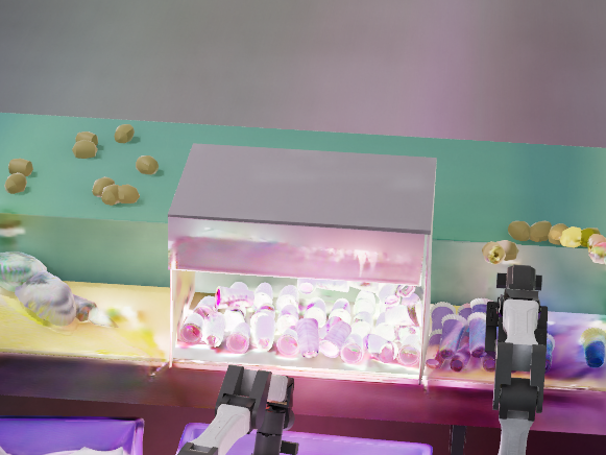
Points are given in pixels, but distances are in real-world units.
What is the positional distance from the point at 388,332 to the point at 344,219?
440 mm

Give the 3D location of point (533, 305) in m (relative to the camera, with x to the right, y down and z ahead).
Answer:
(0.438, 0.148, 3.915)

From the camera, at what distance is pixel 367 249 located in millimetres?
4406

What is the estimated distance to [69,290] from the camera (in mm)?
4808

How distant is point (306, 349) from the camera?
461.9cm

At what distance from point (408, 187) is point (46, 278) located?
2.948 ft

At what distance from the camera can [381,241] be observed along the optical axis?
14.417ft

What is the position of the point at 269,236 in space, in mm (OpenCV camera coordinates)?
(-71, 19, 4411)

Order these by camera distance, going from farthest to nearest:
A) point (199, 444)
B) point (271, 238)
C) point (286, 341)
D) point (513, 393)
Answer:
point (286, 341)
point (271, 238)
point (199, 444)
point (513, 393)

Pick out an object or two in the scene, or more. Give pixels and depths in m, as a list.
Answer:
- purple tray [30, 433]: 4.687 m
- grey-topped box [277, 217]: 4.424 m
- cylinder [240, 343]: 4.699 m

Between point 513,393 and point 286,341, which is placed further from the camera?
point 286,341

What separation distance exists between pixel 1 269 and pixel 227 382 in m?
0.87

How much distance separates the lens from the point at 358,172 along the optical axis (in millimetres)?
4652

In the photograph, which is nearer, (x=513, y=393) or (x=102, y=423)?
(x=513, y=393)

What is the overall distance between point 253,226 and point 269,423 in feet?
1.40

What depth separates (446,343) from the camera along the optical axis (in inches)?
180.49

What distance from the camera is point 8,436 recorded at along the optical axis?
468.6 cm

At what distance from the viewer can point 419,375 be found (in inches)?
178.54
